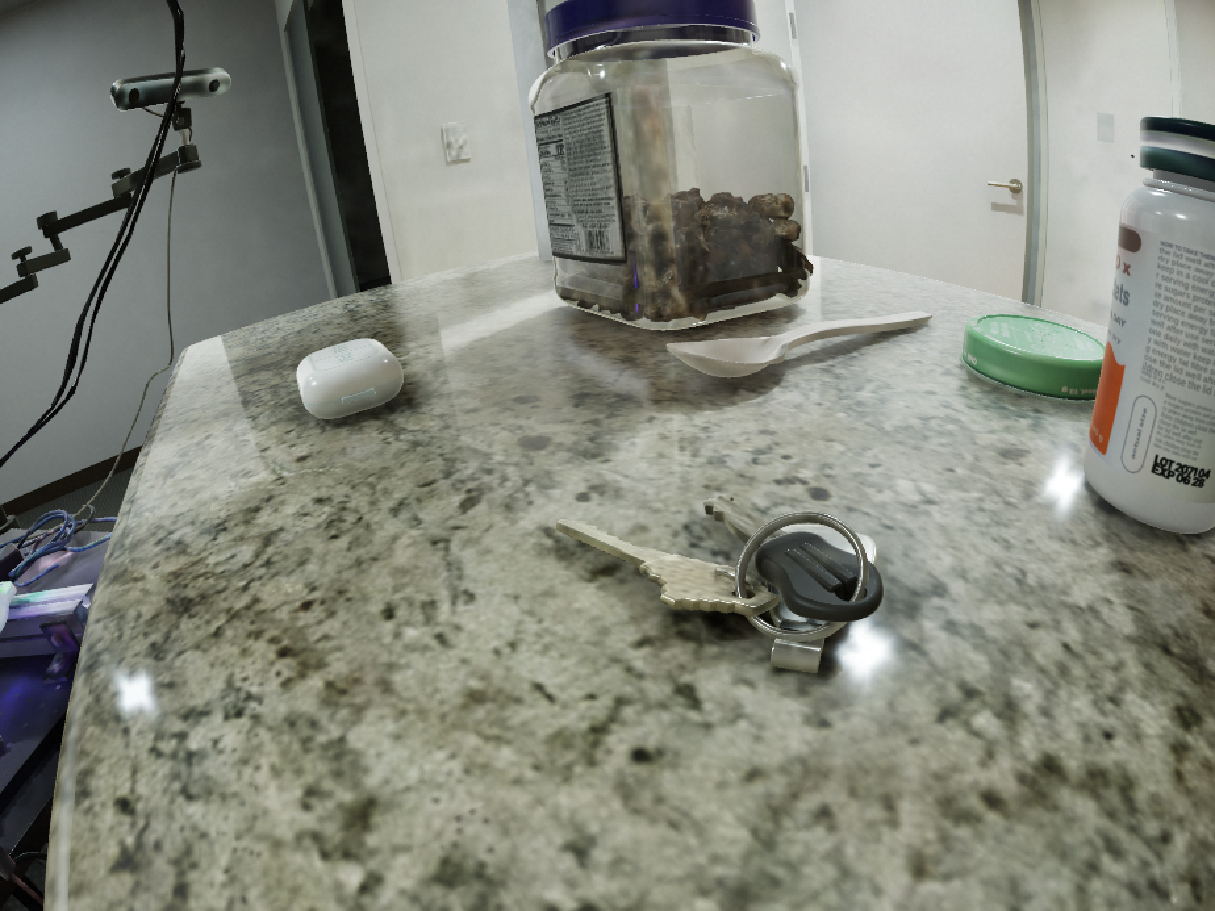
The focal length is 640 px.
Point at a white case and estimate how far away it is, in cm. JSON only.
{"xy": [378, 381], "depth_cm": 24.7}
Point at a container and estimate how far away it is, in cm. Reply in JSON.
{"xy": [656, 199], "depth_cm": 26.0}
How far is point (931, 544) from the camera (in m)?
0.132
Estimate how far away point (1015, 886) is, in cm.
6.2
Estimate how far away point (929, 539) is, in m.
0.134
